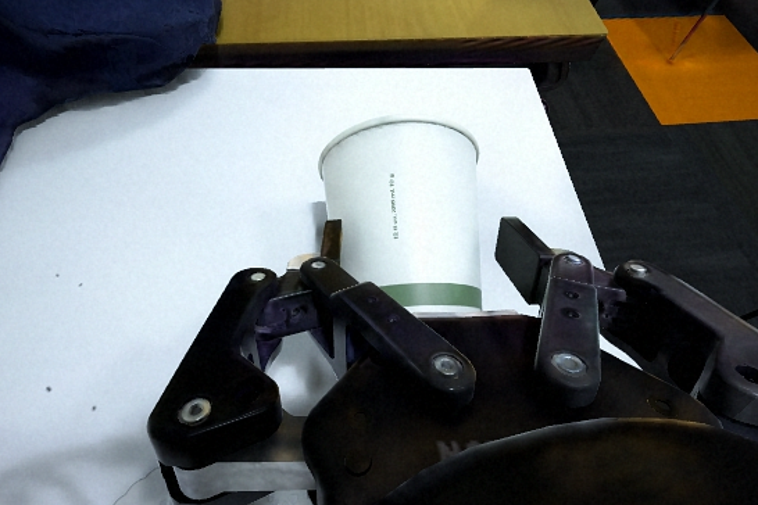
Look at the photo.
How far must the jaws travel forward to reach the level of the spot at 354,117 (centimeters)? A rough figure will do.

Roughly 13 cm.

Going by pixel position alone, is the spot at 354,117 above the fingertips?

Yes.

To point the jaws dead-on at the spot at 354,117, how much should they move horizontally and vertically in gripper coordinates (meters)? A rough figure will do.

It's 0.03 m to the left and 0.03 m up.

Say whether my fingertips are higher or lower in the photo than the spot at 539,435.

The fingertips are higher in the photo.

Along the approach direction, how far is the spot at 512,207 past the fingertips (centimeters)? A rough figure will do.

The spot at 512,207: 7 cm.

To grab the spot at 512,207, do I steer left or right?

It's right for the spot at 512,207.

